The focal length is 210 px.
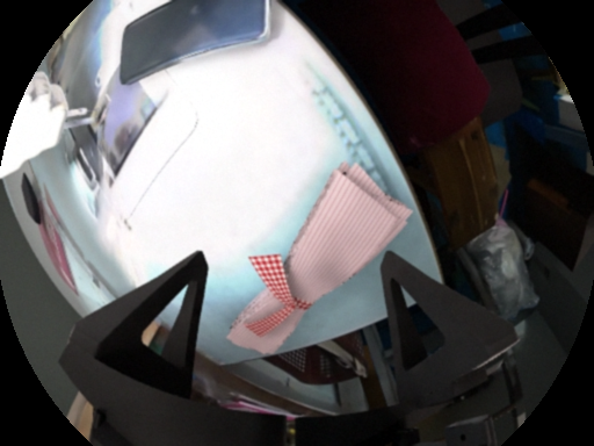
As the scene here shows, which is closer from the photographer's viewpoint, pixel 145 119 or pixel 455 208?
pixel 145 119

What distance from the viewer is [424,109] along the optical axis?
0.350m

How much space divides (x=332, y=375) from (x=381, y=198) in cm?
92.9

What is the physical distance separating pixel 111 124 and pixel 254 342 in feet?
1.048

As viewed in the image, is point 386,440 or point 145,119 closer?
point 386,440

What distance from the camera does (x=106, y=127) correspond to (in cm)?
14.9

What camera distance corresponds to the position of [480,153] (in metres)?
0.388

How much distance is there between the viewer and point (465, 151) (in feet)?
1.292

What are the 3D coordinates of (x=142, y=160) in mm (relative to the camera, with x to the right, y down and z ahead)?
(-162, -65, 168)

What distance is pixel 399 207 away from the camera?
0.489ft

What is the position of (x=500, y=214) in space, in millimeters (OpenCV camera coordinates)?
(1299, -56, 873)

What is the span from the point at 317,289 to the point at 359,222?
7.9cm

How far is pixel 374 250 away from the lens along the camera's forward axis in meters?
0.162

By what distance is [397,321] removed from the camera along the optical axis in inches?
3.37

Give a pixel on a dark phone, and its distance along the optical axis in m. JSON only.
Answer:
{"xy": [212, 30], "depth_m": 0.105}

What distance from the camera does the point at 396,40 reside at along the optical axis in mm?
284

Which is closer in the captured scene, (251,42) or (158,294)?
(158,294)

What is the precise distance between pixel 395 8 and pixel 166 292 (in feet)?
1.934
